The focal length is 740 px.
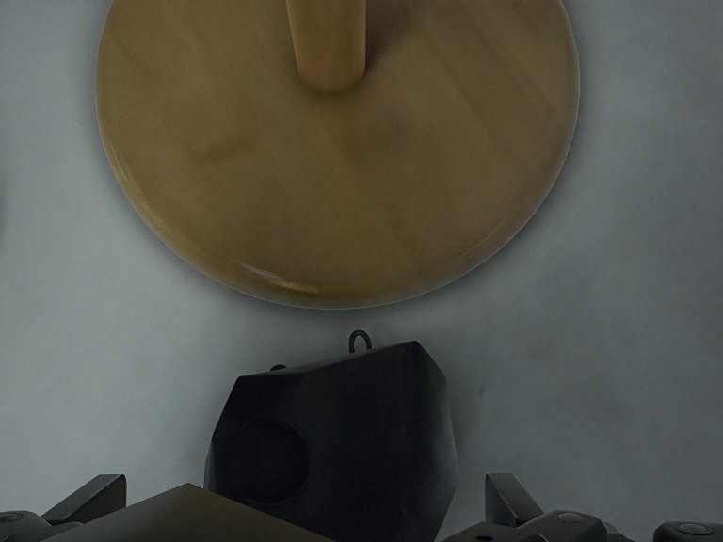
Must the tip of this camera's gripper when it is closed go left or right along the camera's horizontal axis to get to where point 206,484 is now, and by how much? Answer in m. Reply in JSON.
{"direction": "left", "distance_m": 0.028}

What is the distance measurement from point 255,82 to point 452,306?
0.099 metres

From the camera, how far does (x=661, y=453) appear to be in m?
0.229

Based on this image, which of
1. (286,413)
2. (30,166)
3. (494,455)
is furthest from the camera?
(30,166)

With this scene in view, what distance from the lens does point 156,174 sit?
238 mm

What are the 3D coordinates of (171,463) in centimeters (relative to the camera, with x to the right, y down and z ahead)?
(-5.9, 6.0, 23.0)

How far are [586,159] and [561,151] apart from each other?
0.60 inches

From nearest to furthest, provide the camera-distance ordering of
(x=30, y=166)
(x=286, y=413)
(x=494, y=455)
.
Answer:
(x=286, y=413)
(x=494, y=455)
(x=30, y=166)

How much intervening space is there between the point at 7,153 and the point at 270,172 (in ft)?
0.312

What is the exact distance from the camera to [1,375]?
23.7cm

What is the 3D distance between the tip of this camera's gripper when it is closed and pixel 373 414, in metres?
0.027

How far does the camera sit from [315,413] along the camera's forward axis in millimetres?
180

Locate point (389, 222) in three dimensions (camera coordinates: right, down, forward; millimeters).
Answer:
(9, -15, 234)

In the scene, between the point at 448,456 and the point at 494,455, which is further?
the point at 494,455

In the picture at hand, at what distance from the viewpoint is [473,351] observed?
23.7cm

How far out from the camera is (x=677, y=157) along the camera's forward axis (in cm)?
25.2

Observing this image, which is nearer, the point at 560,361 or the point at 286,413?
the point at 286,413

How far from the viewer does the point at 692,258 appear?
244mm

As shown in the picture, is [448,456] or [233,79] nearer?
[448,456]

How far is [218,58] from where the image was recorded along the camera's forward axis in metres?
0.247

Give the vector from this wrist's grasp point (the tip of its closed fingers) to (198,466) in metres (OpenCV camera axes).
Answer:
(-0.039, 0.003, 0.048)

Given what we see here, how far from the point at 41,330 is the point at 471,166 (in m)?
0.149

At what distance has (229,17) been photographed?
0.251 meters

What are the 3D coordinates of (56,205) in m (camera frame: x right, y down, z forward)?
(-0.104, -0.022, 0.250)

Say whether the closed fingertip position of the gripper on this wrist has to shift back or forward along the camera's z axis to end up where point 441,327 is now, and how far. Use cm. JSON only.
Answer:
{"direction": "forward", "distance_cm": 5.7}

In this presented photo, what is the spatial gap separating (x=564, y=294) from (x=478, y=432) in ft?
0.175
